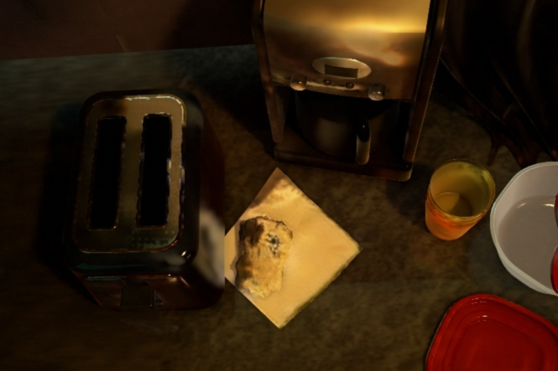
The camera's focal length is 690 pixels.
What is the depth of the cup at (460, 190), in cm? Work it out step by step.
Actual size ~ 8.1 cm
Edges: (429, 190), (495, 190)
Apparent size = 495 - 429 = 66 px
Distance from the camera = focal length * actual size / apparent size = 690 * 8.1 / 66 = 84.7 cm
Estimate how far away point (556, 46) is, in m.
0.852
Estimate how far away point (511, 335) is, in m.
0.857
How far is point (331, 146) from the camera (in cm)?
89.9
